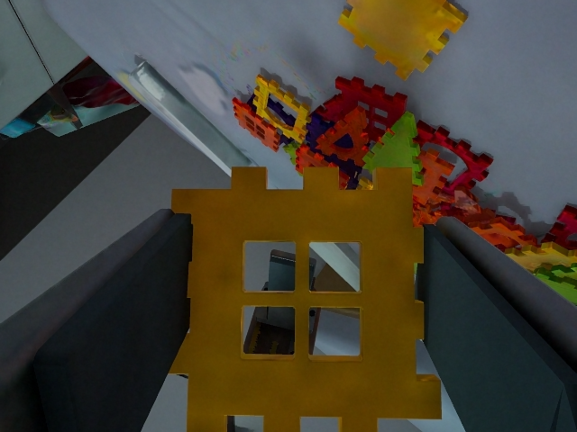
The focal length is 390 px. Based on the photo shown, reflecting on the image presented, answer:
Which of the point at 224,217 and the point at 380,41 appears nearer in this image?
the point at 224,217

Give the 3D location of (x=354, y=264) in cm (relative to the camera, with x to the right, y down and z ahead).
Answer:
(8.1, 5.9, 47.3)

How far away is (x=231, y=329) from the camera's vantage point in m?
0.07

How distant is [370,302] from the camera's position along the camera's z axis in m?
0.07

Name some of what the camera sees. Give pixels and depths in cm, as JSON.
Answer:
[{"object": "white bar", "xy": [224, 148], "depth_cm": 43.2}, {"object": "red interlocking tile", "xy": [480, 175], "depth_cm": 22.7}]

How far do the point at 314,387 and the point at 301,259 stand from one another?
0.077ft

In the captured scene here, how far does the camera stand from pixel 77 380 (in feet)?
0.12

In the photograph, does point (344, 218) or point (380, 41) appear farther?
point (380, 41)

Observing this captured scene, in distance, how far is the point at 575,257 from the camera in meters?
0.22

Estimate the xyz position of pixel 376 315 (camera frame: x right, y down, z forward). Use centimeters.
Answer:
(1.6, 1.8, 7.2)

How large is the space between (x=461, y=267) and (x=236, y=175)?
43 millimetres

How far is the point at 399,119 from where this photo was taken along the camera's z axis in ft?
0.73

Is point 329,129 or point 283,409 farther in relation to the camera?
point 329,129

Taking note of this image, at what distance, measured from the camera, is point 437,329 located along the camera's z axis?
0.211ft

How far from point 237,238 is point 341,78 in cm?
19.2

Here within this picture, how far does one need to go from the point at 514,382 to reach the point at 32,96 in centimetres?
69.8

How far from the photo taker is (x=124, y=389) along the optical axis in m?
0.05

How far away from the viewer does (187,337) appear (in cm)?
7.2
